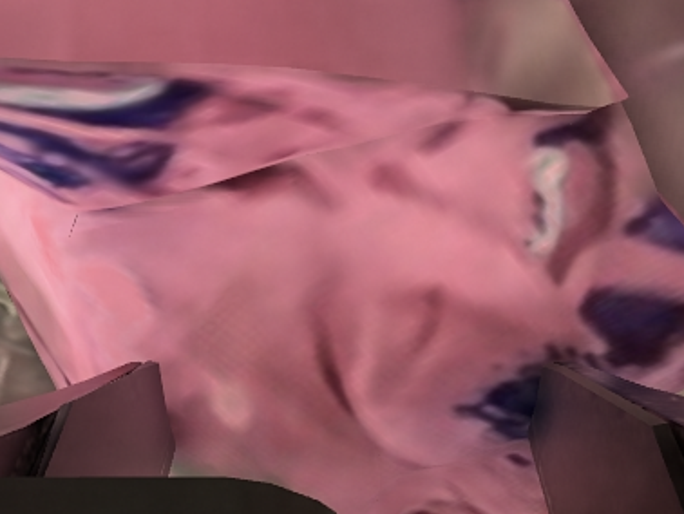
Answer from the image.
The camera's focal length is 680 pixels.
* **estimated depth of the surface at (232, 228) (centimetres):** 11.4
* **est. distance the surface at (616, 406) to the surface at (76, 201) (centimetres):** 9.1
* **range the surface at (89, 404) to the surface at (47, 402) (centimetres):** 0.6
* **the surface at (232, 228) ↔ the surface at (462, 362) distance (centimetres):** 4.9
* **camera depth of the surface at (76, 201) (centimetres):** 11.6
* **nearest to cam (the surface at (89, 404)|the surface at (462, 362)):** surface at (89, 404)
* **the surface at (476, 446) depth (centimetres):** 13.9
